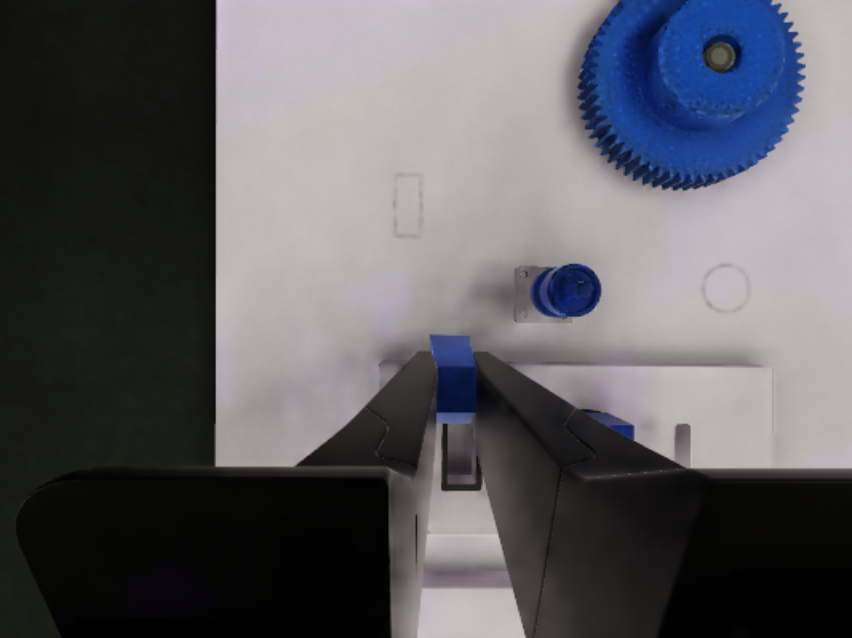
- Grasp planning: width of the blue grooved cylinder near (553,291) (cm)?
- approximately 1.3 centimetres
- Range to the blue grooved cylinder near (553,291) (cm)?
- approximately 11.6 centimetres
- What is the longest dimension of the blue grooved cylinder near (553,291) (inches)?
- approximately 0.7 inches
